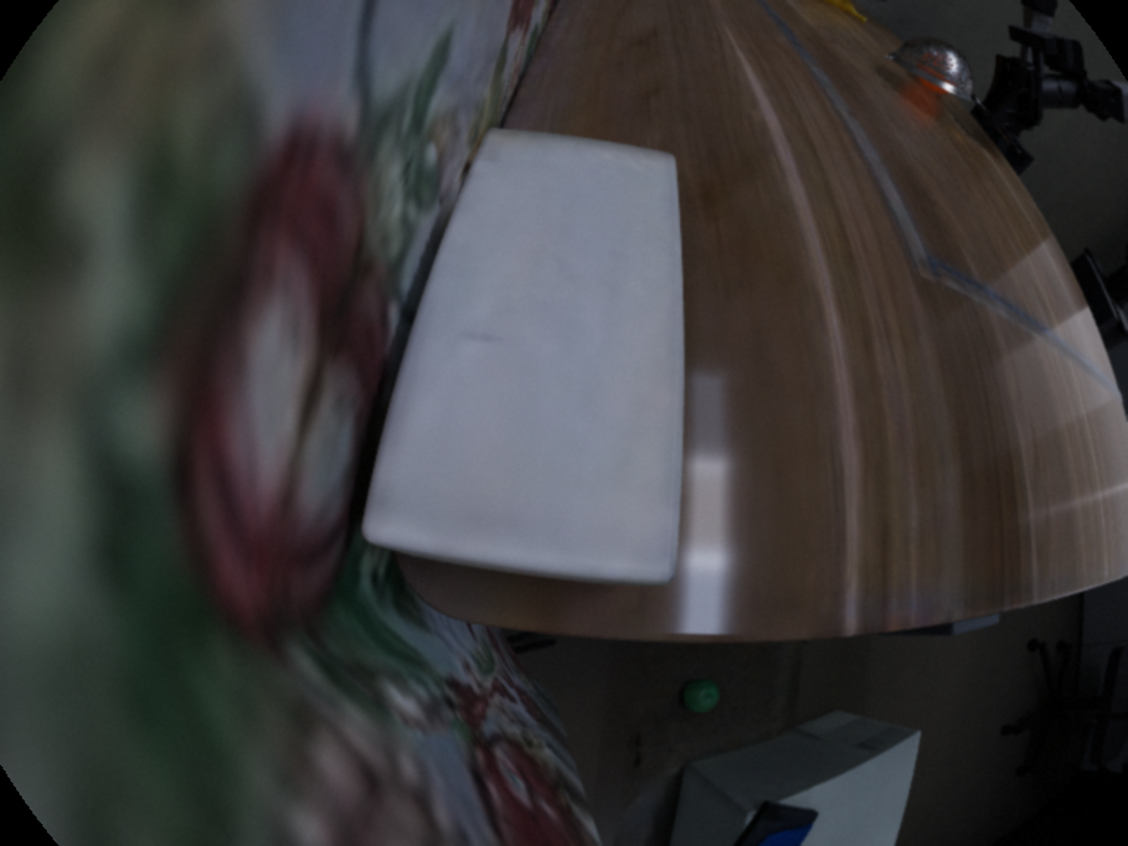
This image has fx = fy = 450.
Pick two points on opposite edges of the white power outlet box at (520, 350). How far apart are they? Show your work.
Real size: about 6.8 cm
Edge pixels: (409, 335), (684, 374)
Size in the image = sqrt((684 - 409)^2 + (374 - 335)^2) = 278 px
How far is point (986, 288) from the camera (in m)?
0.228
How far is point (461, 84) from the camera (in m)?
0.131
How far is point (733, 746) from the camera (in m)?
0.849
